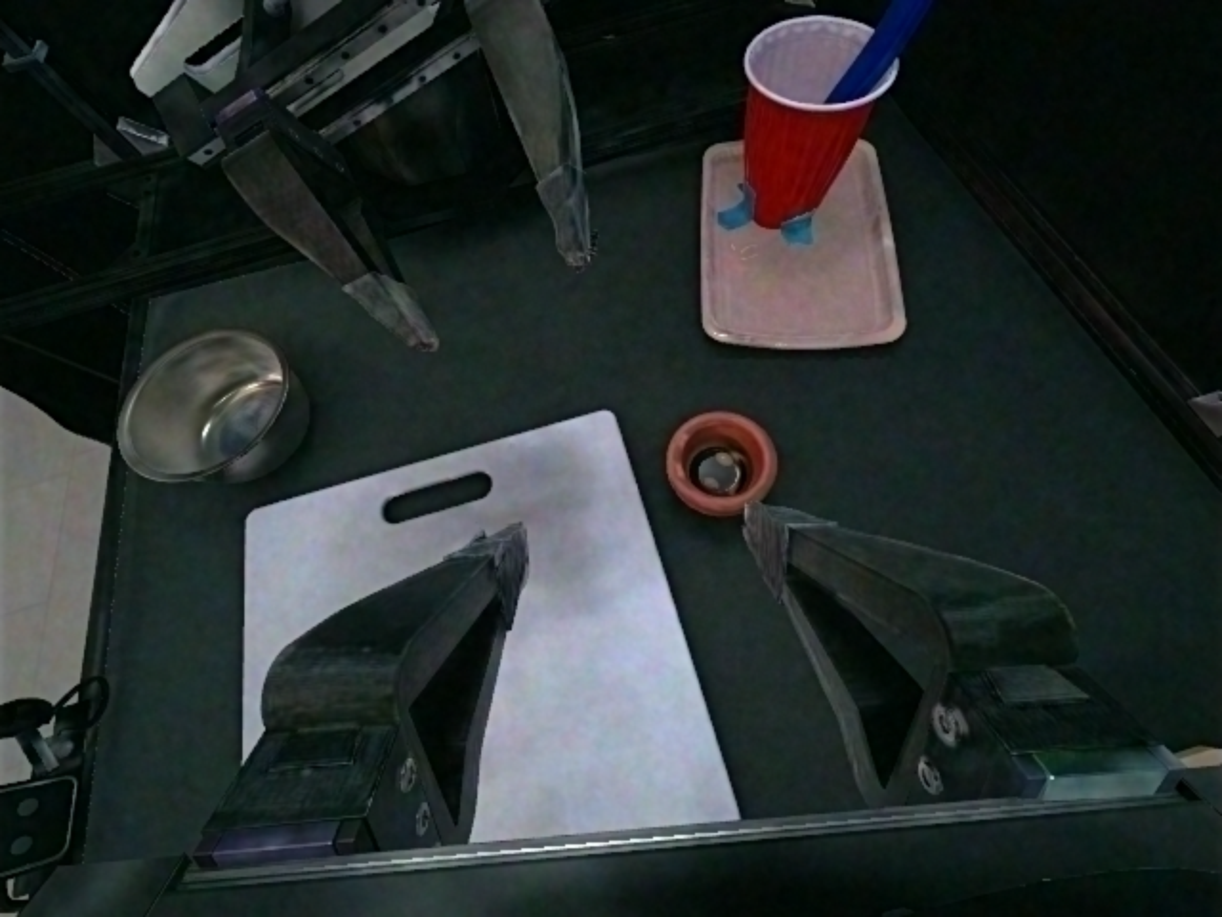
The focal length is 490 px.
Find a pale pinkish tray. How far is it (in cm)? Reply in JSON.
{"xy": [774, 247], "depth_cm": 40.9}
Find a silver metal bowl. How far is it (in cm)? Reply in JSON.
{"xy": [216, 405], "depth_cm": 39.4}
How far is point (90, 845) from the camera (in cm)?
28.9
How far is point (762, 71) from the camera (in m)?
0.356
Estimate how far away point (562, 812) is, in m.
0.268
